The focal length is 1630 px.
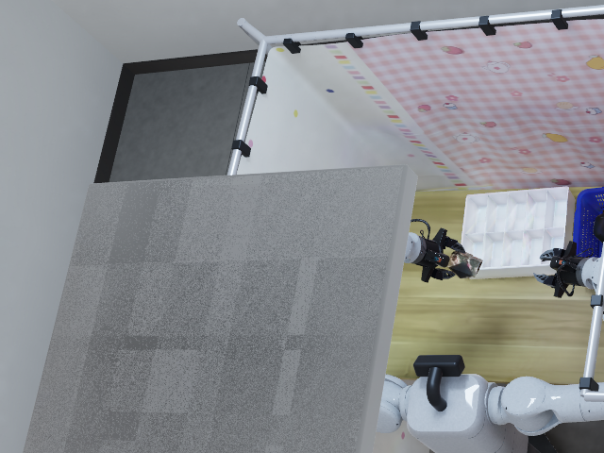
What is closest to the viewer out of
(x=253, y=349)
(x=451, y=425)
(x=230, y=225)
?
(x=253, y=349)

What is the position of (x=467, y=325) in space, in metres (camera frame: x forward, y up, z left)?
(4.737, -0.287, -0.481)

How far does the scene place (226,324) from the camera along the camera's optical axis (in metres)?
2.674

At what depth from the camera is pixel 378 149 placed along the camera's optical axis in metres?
4.794

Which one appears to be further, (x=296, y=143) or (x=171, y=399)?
(x=296, y=143)

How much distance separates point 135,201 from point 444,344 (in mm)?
2090

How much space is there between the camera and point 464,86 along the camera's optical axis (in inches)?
170.32

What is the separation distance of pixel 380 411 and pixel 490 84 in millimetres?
904

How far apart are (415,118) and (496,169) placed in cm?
39.5

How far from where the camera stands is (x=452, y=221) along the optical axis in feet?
16.111

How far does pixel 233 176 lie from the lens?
273.6 cm

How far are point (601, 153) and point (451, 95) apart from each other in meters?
0.472

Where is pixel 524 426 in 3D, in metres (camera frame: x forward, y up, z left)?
(4.034, -0.494, -0.550)

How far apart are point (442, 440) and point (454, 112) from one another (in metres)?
0.940

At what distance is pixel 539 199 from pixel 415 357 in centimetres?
58.7

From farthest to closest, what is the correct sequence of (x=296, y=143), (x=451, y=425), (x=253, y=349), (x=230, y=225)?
(x=296, y=143) > (x=451, y=425) > (x=230, y=225) > (x=253, y=349)

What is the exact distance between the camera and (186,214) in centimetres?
281.2

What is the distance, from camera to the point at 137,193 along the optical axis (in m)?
2.822

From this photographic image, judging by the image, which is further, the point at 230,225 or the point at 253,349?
the point at 230,225

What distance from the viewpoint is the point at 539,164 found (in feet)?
15.373

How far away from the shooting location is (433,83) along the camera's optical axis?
4347 millimetres

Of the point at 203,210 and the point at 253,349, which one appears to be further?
the point at 203,210

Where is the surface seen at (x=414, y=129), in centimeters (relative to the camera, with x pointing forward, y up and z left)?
(458.5, 27.2, -31.7)
